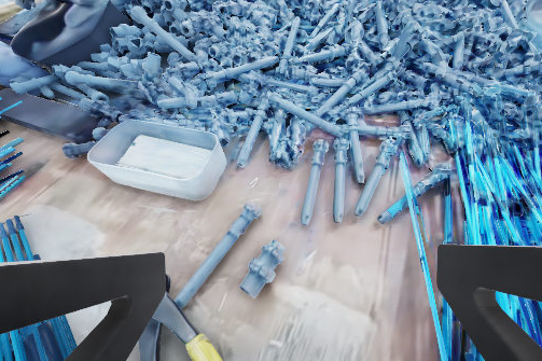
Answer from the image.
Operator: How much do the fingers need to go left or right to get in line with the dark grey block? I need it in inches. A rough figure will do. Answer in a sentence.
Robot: It comes to 13 in left.
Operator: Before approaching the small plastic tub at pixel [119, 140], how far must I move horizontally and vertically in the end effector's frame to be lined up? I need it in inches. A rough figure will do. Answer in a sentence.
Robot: Move the gripper 8 in left and 2 in up.
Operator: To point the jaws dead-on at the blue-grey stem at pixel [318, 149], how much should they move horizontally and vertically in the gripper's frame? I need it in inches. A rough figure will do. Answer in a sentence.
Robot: You'd move 1 in right and 2 in up.
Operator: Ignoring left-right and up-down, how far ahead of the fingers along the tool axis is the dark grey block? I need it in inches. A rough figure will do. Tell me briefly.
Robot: About 8 in along the axis.
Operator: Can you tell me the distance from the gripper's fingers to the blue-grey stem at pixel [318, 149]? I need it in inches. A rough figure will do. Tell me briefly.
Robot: About 7 in.
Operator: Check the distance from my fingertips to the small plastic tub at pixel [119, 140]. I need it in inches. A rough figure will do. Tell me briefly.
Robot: Something like 10 in.
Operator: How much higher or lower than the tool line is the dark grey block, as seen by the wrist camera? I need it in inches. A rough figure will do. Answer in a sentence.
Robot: It's 3 in up.
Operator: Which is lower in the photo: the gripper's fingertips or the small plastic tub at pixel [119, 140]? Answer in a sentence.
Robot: The gripper's fingertips are lower in the photo.
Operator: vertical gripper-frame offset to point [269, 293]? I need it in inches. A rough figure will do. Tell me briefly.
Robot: Around 3 in down, I think.
